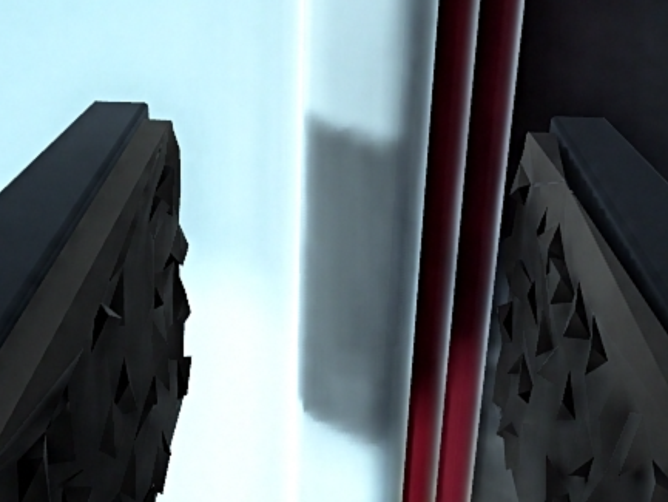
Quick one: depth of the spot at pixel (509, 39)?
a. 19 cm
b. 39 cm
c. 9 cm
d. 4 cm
c

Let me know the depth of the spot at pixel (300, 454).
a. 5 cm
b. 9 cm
b

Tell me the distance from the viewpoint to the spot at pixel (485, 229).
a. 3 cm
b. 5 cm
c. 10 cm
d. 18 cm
c

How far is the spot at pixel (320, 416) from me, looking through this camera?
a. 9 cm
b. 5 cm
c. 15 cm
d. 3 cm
a

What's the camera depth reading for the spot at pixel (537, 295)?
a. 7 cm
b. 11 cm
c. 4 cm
a

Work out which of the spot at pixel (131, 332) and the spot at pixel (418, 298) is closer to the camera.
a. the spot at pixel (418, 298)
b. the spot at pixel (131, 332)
b

